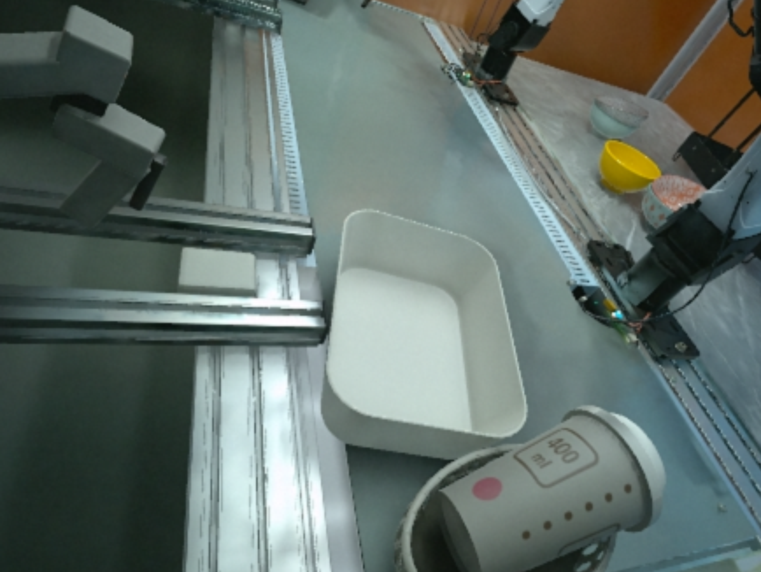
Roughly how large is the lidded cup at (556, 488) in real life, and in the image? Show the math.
Actual size ≈ 14.6 cm
Edge pixels: (442, 531), (657, 451)
Size in the image = sqrt((657 - 442)^2 + (531 - 451)^2) = 229 px
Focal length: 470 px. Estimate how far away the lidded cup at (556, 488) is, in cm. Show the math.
Depth = focal length * actual size / size in the image = 470 * 14.6 / 229 = 30.0 cm
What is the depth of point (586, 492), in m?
0.275
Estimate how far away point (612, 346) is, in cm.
56.8
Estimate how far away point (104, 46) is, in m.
0.256
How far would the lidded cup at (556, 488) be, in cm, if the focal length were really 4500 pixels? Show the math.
Depth = focal length * actual size / size in the image = 4500 * 14.6 / 229 = 286.9 cm
